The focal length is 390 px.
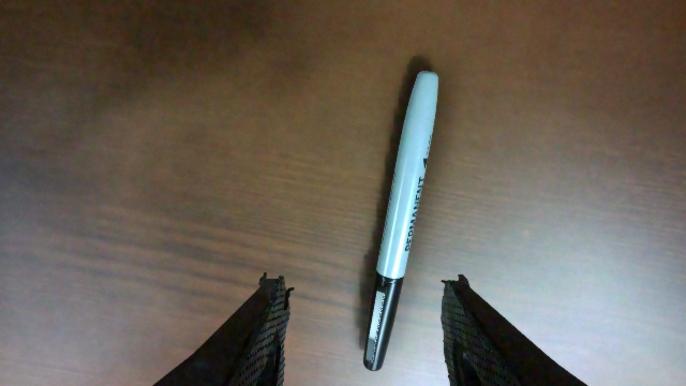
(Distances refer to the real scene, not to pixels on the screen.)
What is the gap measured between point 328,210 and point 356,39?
2.90 inches

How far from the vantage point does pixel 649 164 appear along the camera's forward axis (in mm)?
161

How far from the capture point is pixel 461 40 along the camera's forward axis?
6.04 inches

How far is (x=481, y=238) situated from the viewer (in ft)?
0.569

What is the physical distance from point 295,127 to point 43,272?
148 millimetres

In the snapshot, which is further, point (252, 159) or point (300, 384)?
point (300, 384)

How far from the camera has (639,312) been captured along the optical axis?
17.7cm

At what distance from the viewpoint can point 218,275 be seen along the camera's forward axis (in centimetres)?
18.6

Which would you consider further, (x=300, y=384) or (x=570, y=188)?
(x=300, y=384)

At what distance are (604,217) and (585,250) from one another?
0.054 ft

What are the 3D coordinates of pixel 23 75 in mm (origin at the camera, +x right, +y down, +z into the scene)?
(-140, -51, 168)

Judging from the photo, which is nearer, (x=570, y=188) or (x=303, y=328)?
(x=570, y=188)

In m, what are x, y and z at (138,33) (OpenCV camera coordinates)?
(-0.085, -0.066, 0.161)

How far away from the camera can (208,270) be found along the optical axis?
186 mm

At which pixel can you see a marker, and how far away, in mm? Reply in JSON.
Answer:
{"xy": [419, 114], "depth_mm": 150}

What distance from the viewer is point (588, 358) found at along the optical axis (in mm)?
185

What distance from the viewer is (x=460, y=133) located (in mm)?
162

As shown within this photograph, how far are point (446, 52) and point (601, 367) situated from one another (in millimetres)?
166
